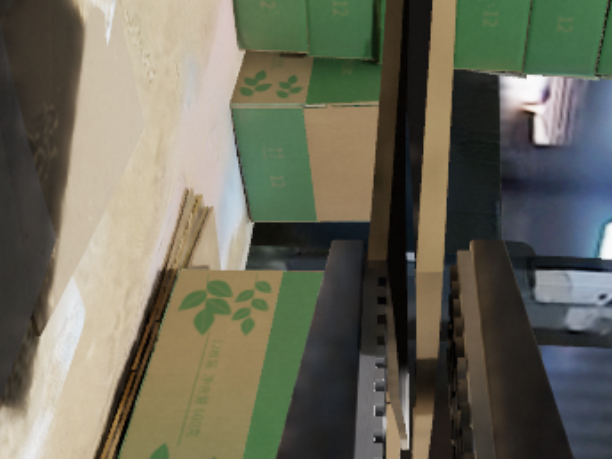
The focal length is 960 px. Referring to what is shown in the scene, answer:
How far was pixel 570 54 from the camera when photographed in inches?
44.39

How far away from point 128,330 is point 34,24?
416 millimetres

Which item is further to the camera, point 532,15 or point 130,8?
point 532,15

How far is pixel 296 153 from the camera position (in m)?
1.201

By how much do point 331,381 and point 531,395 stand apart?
0.076 ft

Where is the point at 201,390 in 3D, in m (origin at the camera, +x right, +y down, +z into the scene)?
(-0.080, 0.125, 0.759)

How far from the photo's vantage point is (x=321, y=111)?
1.151 metres

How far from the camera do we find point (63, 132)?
460 millimetres

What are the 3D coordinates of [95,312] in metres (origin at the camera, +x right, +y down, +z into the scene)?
(-0.152, 0.060, 0.721)

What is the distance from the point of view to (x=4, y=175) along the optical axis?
36.4 centimetres

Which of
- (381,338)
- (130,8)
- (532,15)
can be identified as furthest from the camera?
(532,15)

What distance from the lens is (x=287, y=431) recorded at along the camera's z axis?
0.107 meters

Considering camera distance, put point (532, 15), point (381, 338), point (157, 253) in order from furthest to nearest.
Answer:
point (532, 15) → point (157, 253) → point (381, 338)

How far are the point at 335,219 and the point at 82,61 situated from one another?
0.806 metres

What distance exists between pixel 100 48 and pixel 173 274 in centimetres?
40.3

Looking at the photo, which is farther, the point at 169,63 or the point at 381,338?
the point at 169,63

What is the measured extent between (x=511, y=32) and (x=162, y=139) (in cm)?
46.6

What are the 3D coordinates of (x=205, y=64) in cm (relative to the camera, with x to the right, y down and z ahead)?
(-10.5, -17.4, 103.4)

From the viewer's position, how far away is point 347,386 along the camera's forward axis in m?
0.112

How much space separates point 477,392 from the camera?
111 mm

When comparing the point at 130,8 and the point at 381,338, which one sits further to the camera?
the point at 130,8

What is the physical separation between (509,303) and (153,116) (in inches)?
29.43

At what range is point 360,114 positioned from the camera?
1.151 m
